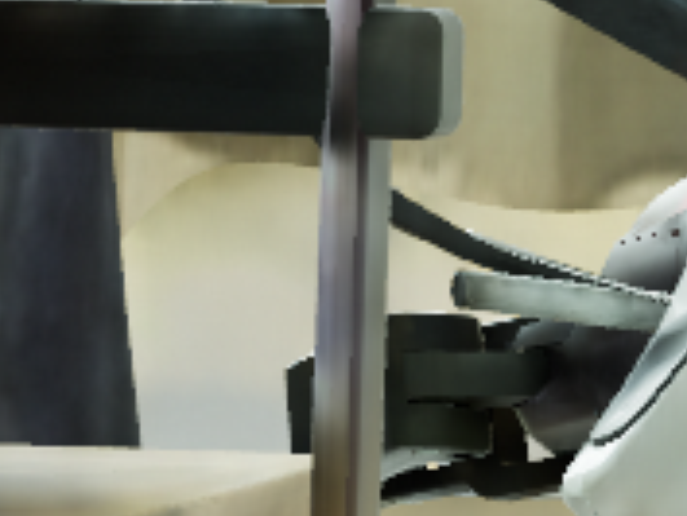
- Tell me how far into the scene the spot at column 483, row 339 sits, measured from the camera. Reply in plain English.
- Looking through the camera, the spot at column 483, row 339 is about 147.9cm away.
- Looking at this photo, is the spot at column 261, row 79 or the spot at column 568, row 323 farther from where the picture was taken? Reply in plain English.
- Of the spot at column 261, row 79 and the spot at column 568, row 323, the one with the larger depth is the spot at column 568, row 323.
- How far back from the lens is the spot at column 110, row 75? Reply in plain English.
- The camera is separated from the spot at column 110, row 75 by 91.6cm.
- Estimate how far from the lens the spot at column 48, row 455 is. Reply in plain English.
- Looking through the camera, the spot at column 48, row 455 is about 100.4cm away.
- what is distance of the spot at column 304, row 75 to the camera
Reply in plain English.
- The distance from the camera to the spot at column 304, row 75 is 91.1cm.
